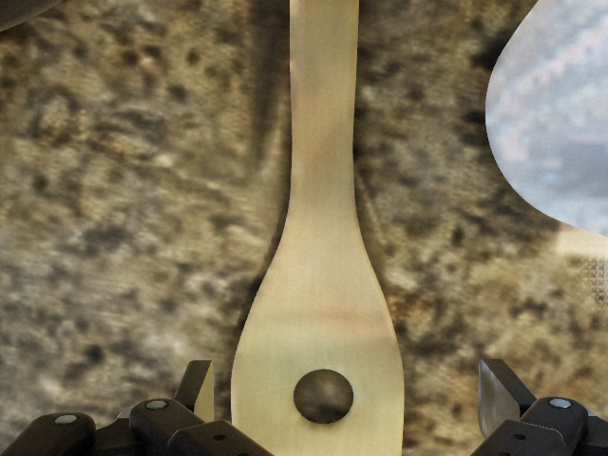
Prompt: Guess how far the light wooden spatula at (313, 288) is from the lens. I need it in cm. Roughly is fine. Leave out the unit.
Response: 23

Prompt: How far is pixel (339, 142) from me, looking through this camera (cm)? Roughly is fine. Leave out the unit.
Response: 23

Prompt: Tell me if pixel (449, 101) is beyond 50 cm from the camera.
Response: No

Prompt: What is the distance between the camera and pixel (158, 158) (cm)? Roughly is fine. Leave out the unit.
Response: 24

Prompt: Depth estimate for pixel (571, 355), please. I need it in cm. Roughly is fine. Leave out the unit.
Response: 24

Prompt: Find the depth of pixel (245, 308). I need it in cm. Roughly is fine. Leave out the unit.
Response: 24

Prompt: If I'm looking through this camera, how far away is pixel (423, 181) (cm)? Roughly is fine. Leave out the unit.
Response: 24

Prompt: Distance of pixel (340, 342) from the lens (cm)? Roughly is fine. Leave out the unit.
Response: 23

